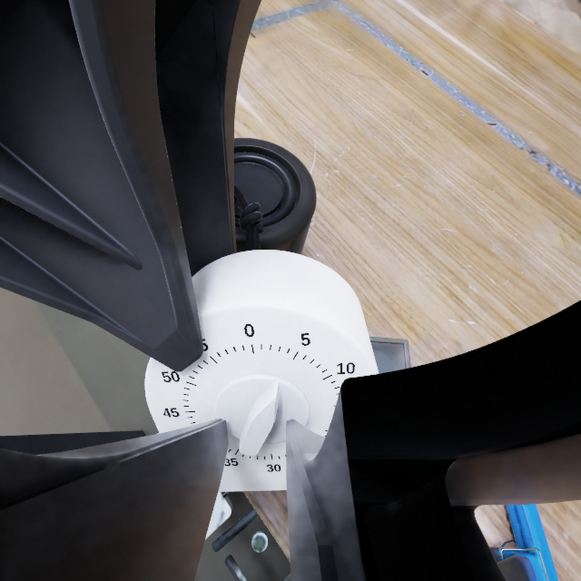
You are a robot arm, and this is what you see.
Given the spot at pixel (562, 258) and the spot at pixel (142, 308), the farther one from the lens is the spot at pixel (562, 258).
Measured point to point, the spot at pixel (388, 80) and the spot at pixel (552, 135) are 8.7 inches apart.
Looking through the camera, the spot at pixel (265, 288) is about 3.6 inches away.
